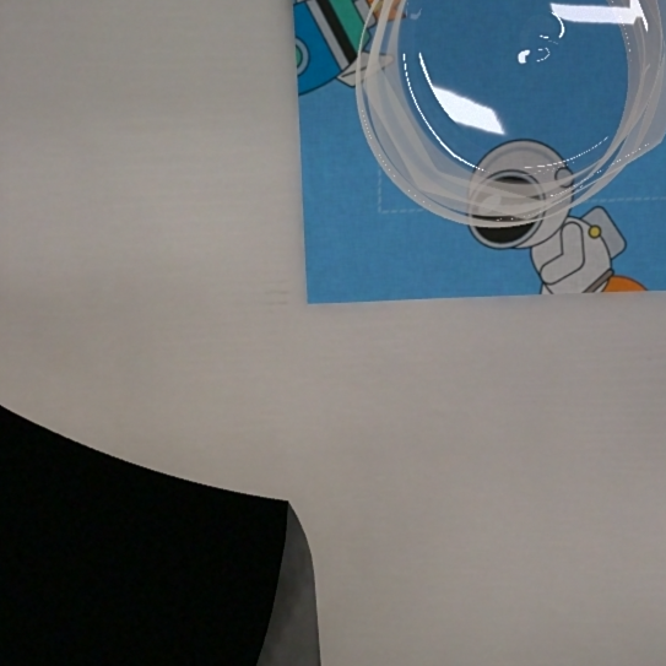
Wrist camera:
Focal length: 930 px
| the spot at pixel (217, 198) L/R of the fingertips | left |
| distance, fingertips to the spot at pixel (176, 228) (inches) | 7.6 |
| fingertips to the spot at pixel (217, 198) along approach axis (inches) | 7.0 |
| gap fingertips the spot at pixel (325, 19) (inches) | 7.9 |
